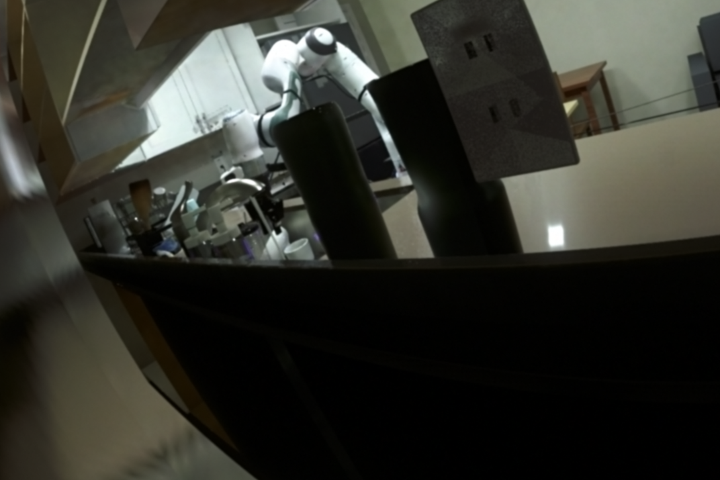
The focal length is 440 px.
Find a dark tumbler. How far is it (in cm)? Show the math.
Location: (322, 141)
Edges: (303, 202), (366, 178)
Size in the image = sqrt((366 - 303)**2 + (202 - 178)**2) = 67 px
True size ~ 9.0 cm
Distance from the camera = focal length * true size / size in the image = 440 * 9.0 / 67 = 59.1 cm
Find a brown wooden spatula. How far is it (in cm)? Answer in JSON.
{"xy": [143, 188], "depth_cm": 135.6}
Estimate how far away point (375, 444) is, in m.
0.572
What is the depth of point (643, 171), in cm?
51.2
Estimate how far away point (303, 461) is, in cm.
84.5
